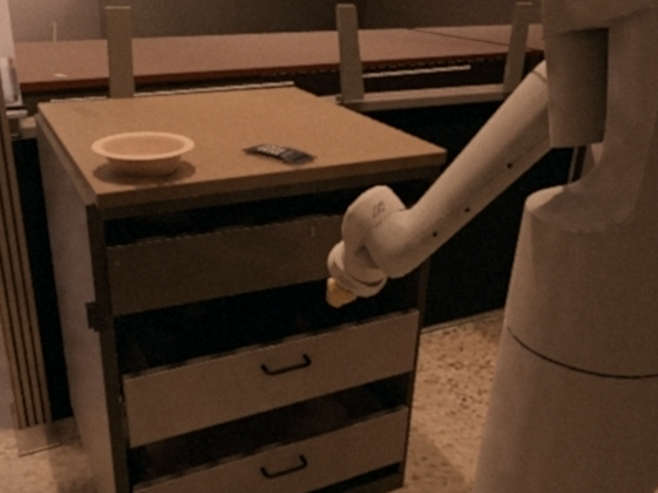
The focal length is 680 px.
Input: depth from camera for the spot at (302, 147)
Output: 4.1 feet
Input: depth from camera for the bowl at (138, 150)
Output: 3.7 feet
Input: depth from camera for the spot at (470, 302)
Output: 8.1 feet
Input: depth from camera for the spot at (651, 128)
Output: 1.5 feet
